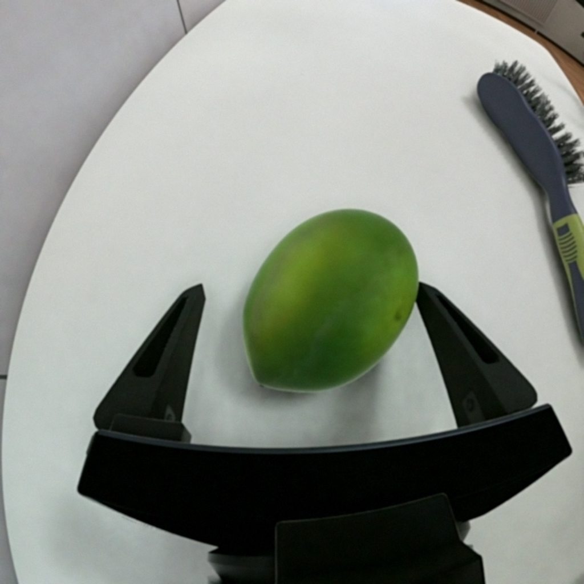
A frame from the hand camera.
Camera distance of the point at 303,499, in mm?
Roughly 40 millimetres.
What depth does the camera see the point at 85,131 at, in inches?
About 6.8 inches.
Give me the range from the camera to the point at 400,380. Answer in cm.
It's 14.4 centimetres away.
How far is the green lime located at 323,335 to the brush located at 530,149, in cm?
~24.4 centimetres
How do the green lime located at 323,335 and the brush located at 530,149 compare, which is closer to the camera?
It looks like the green lime is nearer.
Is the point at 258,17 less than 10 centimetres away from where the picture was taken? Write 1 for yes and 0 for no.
0
